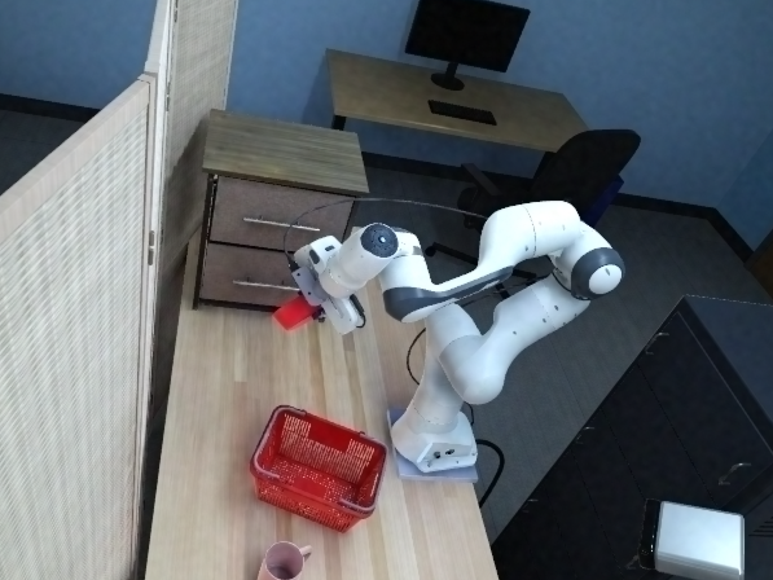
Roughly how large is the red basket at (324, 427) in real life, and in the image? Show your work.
True size ≈ 27.9 cm
Edge pixels: (257, 444), (379, 492)
Apparent size = √((379 - 257)² + (492 - 444)²) = 131 px
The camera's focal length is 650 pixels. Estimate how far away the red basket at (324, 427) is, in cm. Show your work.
Distance from the camera = focal length · true size / apparent size = 650 · 27.9 / 131 = 138.4 cm
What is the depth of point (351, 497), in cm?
151.2
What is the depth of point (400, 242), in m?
1.202
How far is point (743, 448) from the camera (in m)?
1.123
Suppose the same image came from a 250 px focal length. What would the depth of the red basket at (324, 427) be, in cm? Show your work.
Distance from the camera = focal length · true size / apparent size = 250 · 27.9 / 131 = 53.2 cm
